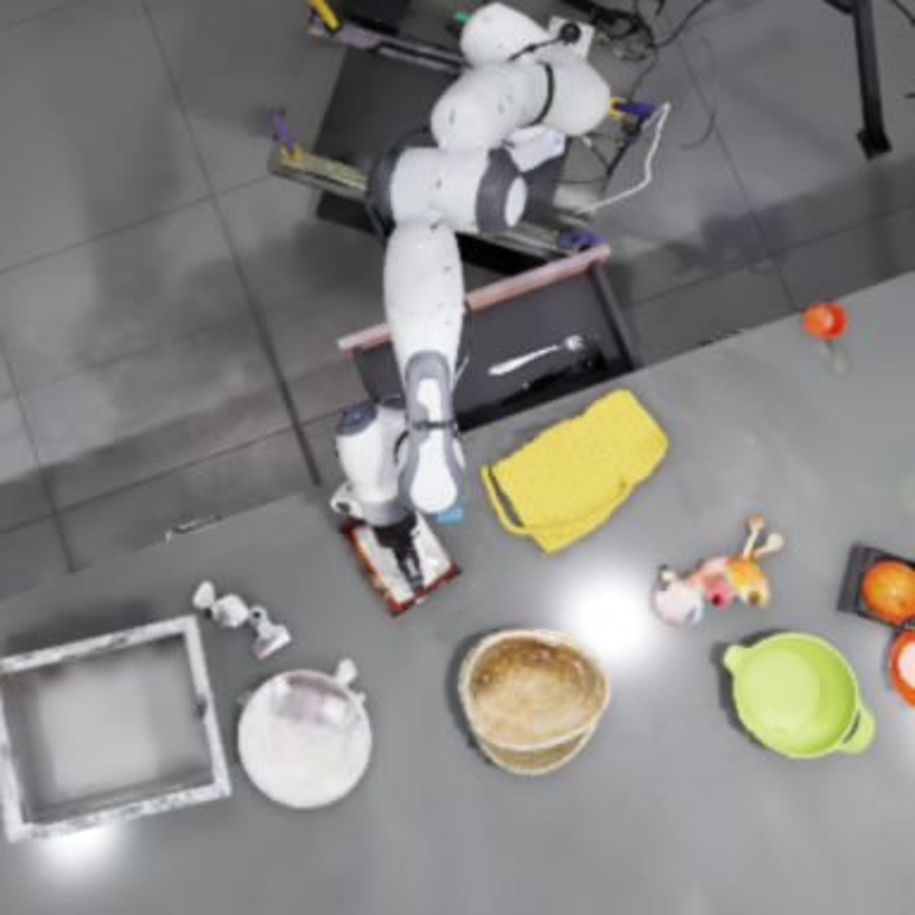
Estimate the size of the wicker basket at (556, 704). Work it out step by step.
Real size ≈ 23.1 cm
Edges: (462, 689), (609, 689)
Size in the image = 609 − 462 = 147 px
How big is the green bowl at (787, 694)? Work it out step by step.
Real size ≈ 18.3 cm
Edges: (739, 712), (855, 683)
Size in the image = √((855 − 739)² + (712 − 683)²) = 120 px
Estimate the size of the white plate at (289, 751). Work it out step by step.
Real size ≈ 21.3 cm
Edges: (305, 670), (305, 807)
Size in the image = 807 − 670 = 137 px
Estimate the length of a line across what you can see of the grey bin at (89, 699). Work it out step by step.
Real size ≈ 27.2 cm
Edges: (81, 641), (123, 821)
Size in the image = √((123 − 81)² + (821 − 641)²) = 185 px
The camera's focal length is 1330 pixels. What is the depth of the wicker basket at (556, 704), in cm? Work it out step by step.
Depth = focal length × real size / size in the image = 1330 × 23.1 / 147 = 209.0 cm
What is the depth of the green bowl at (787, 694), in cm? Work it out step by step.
Depth = focal length × real size / size in the image = 1330 × 18.3 / 120 = 202.8 cm
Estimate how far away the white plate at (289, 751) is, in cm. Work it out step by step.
Depth = focal length × real size / size in the image = 1330 × 21.3 / 137 = 206.8 cm
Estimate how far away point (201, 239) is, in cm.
326.8
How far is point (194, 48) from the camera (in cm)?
336.0
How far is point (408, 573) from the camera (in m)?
2.035
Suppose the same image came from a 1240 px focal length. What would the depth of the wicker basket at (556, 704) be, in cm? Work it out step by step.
Depth = focal length × real size / size in the image = 1240 × 23.1 / 147 = 194.9 cm
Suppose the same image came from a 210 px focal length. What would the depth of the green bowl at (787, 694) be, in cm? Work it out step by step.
Depth = focal length × real size / size in the image = 210 × 18.3 / 120 = 32.0 cm
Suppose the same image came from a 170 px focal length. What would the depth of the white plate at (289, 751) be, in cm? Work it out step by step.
Depth = focal length × real size / size in the image = 170 × 21.3 / 137 = 26.4 cm
